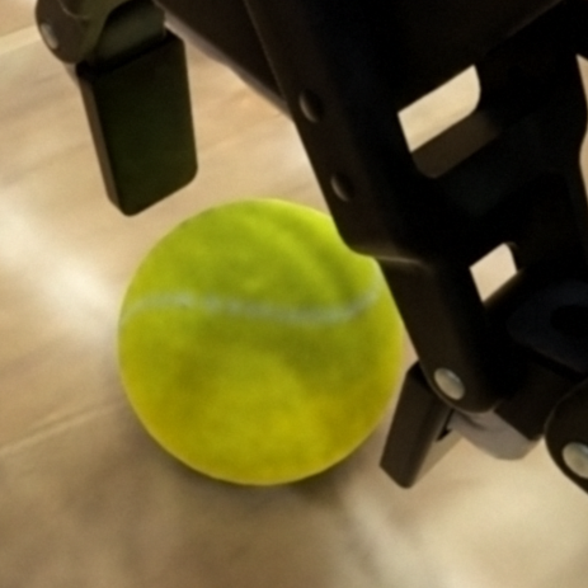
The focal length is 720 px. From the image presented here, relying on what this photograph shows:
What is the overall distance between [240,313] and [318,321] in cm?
1.5

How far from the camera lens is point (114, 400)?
18.6 centimetres

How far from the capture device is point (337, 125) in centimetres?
7.6

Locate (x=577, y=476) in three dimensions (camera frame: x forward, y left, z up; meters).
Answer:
(0.082, -0.032, -0.021)

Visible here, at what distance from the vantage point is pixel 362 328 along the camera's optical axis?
14.0 cm

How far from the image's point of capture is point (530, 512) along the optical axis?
6.70 inches

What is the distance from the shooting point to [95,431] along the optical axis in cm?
18.0

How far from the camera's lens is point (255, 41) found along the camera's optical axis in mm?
91

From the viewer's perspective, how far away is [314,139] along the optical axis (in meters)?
0.080

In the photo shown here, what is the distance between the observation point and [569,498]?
0.173m

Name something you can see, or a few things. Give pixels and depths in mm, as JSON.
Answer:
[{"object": "yellow ball", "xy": [239, 292], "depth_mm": 134}]

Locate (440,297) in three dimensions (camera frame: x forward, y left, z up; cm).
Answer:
(8.5, -1.7, -0.1)

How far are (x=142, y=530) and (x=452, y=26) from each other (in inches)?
5.29
